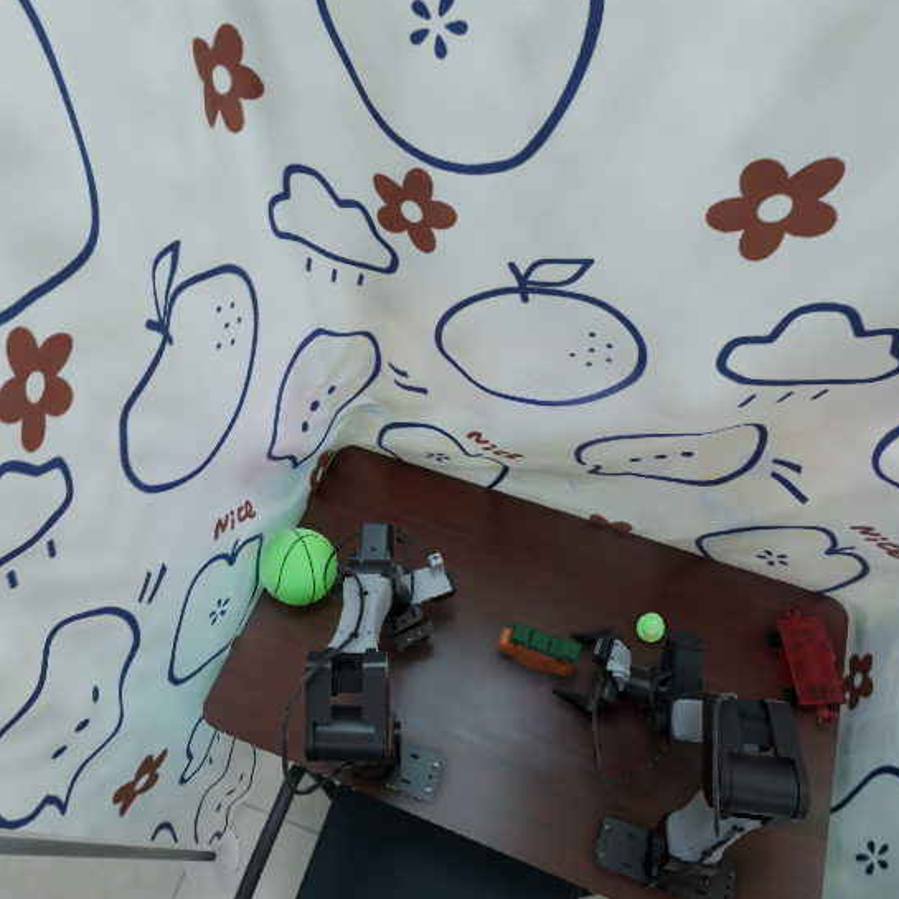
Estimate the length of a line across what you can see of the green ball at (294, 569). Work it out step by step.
Actual span ≈ 13.2 cm
Edges: (289, 603), (301, 528)
Span in the image = √((301 - 289)² + (603 - 528)²) = 76 px
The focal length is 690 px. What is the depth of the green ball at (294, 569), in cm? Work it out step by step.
Depth = focal length × actual span / span in the image = 690 × 13.2 / 76 = 119.8 cm
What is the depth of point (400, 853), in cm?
130.6
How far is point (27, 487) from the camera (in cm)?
64.5
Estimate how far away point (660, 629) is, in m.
1.203
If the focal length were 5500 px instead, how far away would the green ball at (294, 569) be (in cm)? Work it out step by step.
Depth = focal length × actual span / span in the image = 5500 × 13.2 / 76 = 955.3 cm
